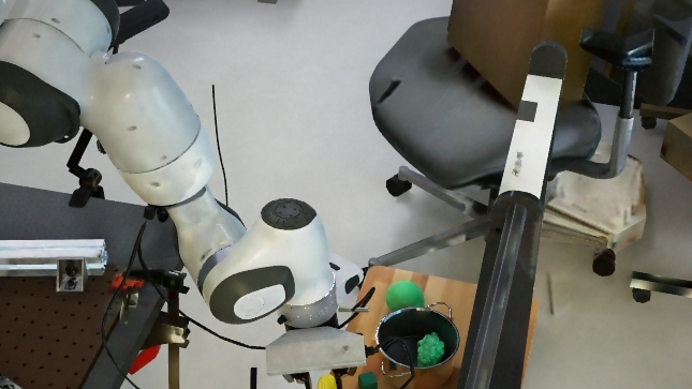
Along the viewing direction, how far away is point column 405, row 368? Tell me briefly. Somewhere near 1.55 metres.
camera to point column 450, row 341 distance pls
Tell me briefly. Estimated at 1.63 metres.
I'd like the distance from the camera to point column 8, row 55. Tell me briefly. Looks like 1.04 metres.
